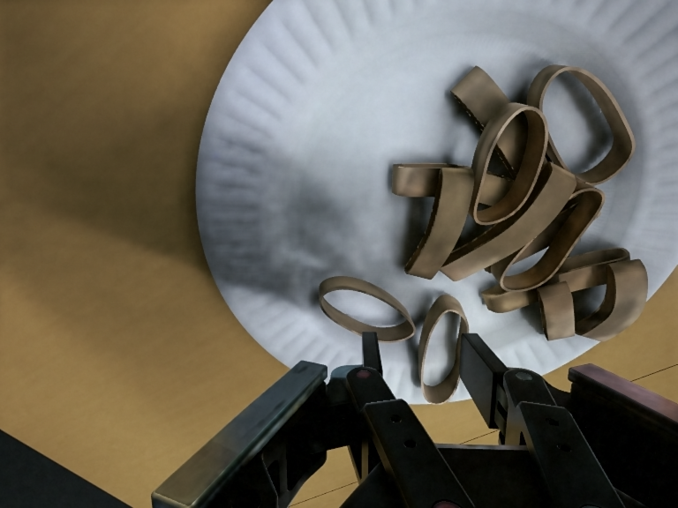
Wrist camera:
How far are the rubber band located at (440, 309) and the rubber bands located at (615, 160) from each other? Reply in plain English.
Straight-line distance, the rubber band located at (440, 309) to the rubber bands located at (615, 160): 3.9 in.

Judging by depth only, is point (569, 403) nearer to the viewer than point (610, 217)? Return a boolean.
true

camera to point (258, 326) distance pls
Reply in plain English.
The distance between the lens and point (258, 326) is 7.2 in.

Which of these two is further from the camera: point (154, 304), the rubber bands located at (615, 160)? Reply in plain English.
Of point (154, 304) and the rubber bands located at (615, 160), the one farther from the camera is point (154, 304).

